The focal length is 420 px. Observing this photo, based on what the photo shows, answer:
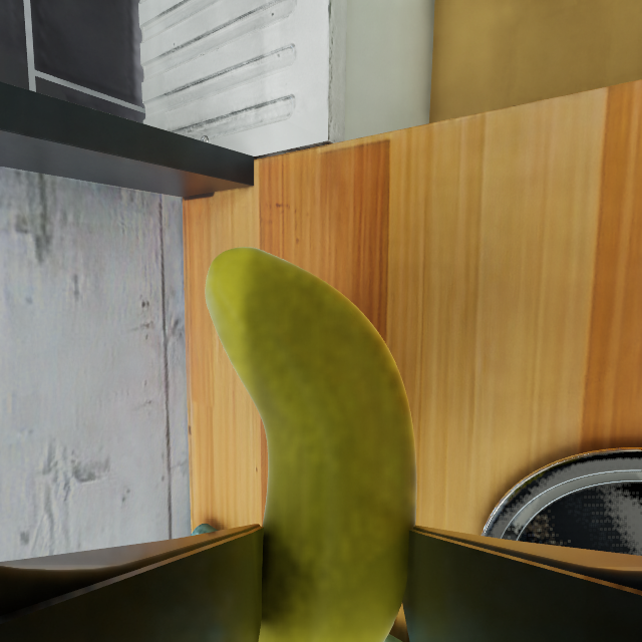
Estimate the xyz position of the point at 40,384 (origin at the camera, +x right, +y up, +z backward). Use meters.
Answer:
(-0.108, -0.024, -0.162)

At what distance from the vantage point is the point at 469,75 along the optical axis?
213 mm

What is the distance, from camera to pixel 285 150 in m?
0.167

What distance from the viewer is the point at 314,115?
15.7cm

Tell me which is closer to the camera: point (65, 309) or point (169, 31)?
point (65, 309)

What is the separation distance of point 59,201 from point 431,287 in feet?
0.469

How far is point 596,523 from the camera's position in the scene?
0.113m

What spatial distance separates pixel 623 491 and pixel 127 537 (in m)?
0.197

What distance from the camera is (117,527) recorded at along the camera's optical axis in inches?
7.55

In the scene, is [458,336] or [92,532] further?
[92,532]

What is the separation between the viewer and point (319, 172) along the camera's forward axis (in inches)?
6.19

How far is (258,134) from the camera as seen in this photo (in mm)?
173

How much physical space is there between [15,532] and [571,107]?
231mm

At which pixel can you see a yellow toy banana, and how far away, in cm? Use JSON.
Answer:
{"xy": [324, 452], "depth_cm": 7.1}

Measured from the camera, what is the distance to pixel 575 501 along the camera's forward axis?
116 millimetres

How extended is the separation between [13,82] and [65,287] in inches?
3.42

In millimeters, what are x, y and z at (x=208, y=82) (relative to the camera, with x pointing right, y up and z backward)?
(-51, 107, -190)
